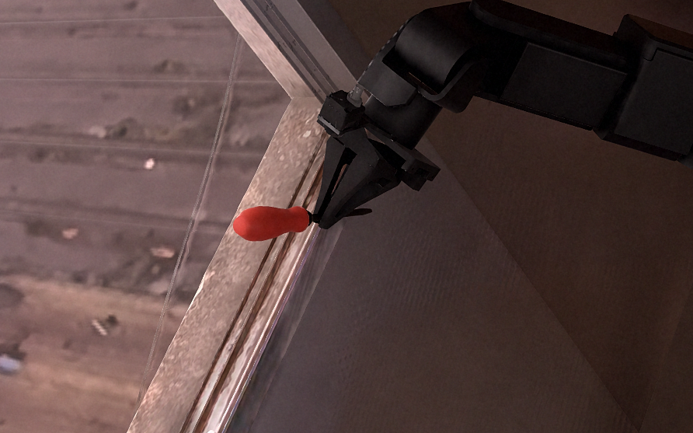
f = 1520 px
Estimate depth: point (192,338). Round it.
=> 1.5 m
How far does point (292,342) lie from the point of view of this shot? Round it.
=> 1.5 m
Does point (372,329) fall at a range of less than 3 m from the camera? Return a boolean.
=> True
What depth would a depth sensor at the camera report for point (384,374)? Round it.
=> 1.6 m
How far does the camera sit from point (678,202)? Round it.
=> 2.2 m
How far away does point (325,283) sit from the point where this was shot? Round it.
=> 1.5 m
